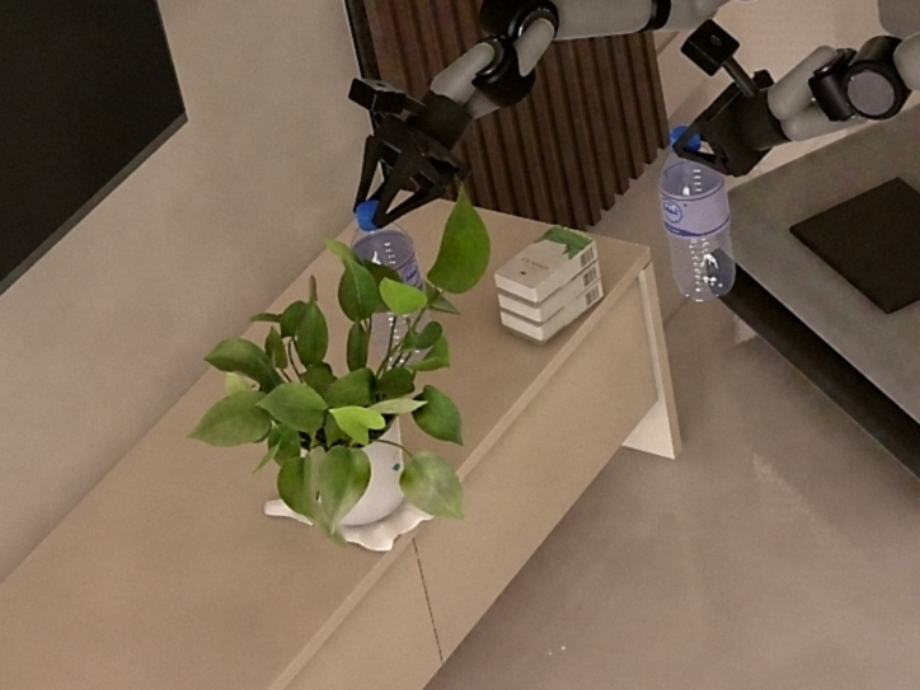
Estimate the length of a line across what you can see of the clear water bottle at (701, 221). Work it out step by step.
Physical size ≈ 6.7 cm
Edges: (664, 227), (730, 218)
Size in the image = sqrt((730 - 664)^2 + (227 - 218)^2) = 67 px
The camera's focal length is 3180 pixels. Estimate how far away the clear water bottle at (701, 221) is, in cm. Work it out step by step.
Distance from the camera = focal length * physical size / size in the image = 3180 * 6.7 / 67 = 318.0 cm
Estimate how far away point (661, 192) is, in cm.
319.1
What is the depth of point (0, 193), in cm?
284.0
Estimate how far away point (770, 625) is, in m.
3.34
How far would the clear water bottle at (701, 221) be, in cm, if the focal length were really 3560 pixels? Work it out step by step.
Distance from the camera = focal length * physical size / size in the image = 3560 * 6.7 / 67 = 356.0 cm
